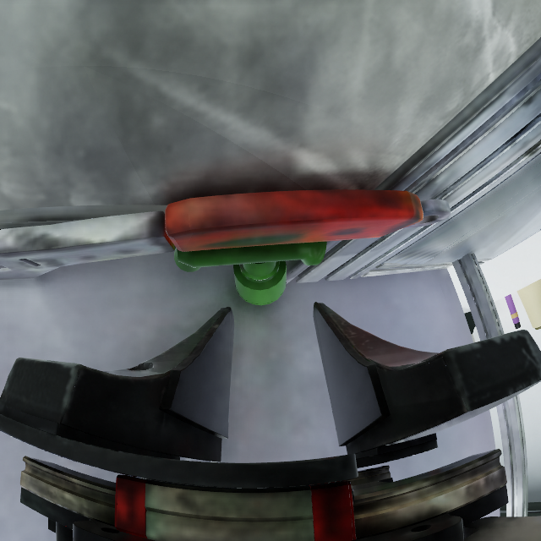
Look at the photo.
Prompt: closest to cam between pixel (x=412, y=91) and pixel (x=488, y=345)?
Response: pixel (x=488, y=345)

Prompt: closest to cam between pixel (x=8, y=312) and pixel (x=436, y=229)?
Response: pixel (x=8, y=312)

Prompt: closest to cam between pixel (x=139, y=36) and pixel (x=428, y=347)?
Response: pixel (x=139, y=36)

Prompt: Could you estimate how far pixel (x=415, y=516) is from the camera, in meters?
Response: 0.022

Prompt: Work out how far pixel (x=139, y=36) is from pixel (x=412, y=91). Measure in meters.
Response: 0.075

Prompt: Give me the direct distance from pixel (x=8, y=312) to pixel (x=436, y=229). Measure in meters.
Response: 0.288

